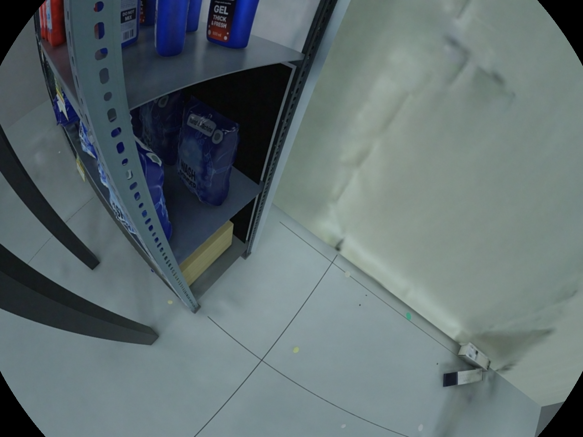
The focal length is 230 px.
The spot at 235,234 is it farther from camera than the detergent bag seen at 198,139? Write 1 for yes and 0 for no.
1
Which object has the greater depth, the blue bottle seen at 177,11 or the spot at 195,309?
the spot at 195,309
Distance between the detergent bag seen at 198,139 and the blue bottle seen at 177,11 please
about 11.3 inches
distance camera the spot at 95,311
about 12.9 inches
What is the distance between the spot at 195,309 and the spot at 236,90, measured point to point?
about 32.0 inches
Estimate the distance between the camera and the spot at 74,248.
about 23.6 inches
